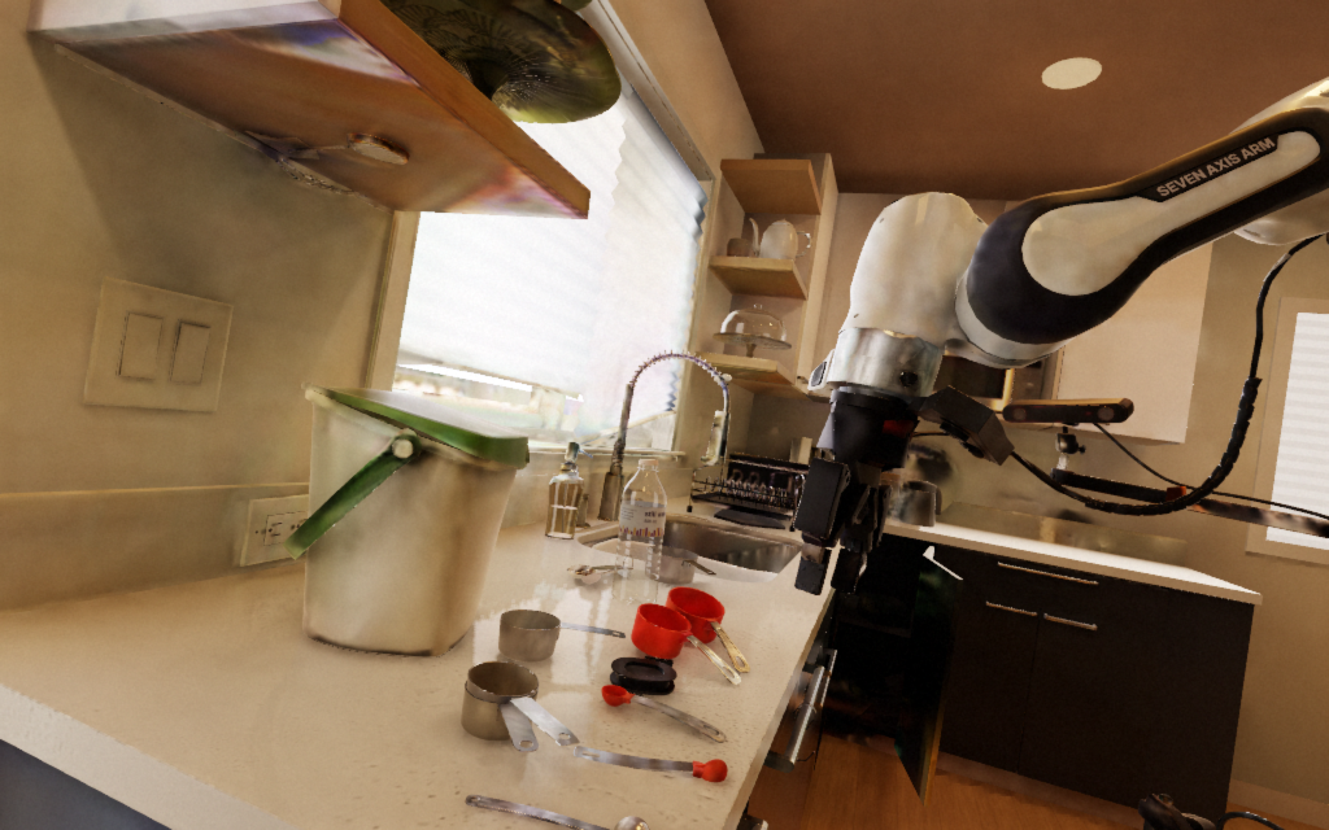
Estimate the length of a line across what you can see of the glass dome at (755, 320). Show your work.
Real span: about 20.7 cm
Opposite edges: (728, 316), (783, 324)
Span in pixels = sqrt((783 - 728)^2 + (324 - 316)^2) = 56 px
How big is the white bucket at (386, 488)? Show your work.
Real span: about 24.0 cm
Opposite edges: (387, 653), (418, 397)
Span in pixels = sqrt((418 - 387)^2 + (653 - 397)^2) = 258 px
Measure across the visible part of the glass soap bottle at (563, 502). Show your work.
Real span: about 18.9 cm
Opposite edges: (555, 539), (577, 443)
Span in pixels = sqrt((577 - 555)^2 + (539 - 443)^2) = 98 px
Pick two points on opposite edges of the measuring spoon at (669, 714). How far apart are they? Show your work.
Real span: about 11.0 cm
Opposite edges: (601, 691), (723, 733)
Span in pixels = sqrt((723 - 601)^2 + (733 - 691)^2) = 129 px
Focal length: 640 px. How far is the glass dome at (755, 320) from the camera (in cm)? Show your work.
Depth = focal length * real span / span in pixels = 640 * 20.7 / 56 = 236.6 cm
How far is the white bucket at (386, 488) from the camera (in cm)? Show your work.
Depth = focal length * real span / span in pixels = 640 * 24.0 / 258 = 59.5 cm
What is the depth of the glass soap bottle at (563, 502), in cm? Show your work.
Depth = focal length * real span / span in pixels = 640 * 18.9 / 98 = 123.4 cm
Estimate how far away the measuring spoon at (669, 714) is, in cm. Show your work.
Depth = focal length * real span / span in pixels = 640 * 11.0 / 129 = 54.6 cm
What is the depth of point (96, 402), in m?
0.608
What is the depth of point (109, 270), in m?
0.607
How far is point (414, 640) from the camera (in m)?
0.593
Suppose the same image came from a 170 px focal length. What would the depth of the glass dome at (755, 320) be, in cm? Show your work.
Depth = focal length * real span / span in pixels = 170 * 20.7 / 56 = 62.8 cm
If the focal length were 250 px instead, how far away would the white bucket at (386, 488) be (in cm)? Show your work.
Depth = focal length * real span / span in pixels = 250 * 24.0 / 258 = 23.3 cm
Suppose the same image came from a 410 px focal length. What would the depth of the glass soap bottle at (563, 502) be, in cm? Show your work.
Depth = focal length * real span / span in pixels = 410 * 18.9 / 98 = 79.1 cm
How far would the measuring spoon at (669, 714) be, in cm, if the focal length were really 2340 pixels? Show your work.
Depth = focal length * real span / span in pixels = 2340 * 11.0 / 129 = 199.5 cm
